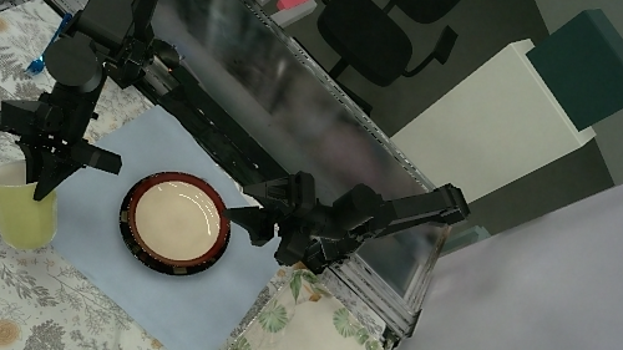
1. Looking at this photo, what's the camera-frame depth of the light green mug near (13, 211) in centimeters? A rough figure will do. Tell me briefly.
59 centimeters or so.
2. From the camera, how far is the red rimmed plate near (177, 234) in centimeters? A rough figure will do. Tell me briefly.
Maybe 87 centimeters.
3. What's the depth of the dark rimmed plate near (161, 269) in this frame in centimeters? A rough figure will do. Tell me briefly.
Close to 81 centimeters.
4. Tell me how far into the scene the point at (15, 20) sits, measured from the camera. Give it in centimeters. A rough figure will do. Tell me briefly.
92 centimeters.
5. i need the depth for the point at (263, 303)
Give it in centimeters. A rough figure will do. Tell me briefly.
Somewhere near 92 centimeters.
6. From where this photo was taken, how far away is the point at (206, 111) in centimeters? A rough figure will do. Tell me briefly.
It's 107 centimeters away.
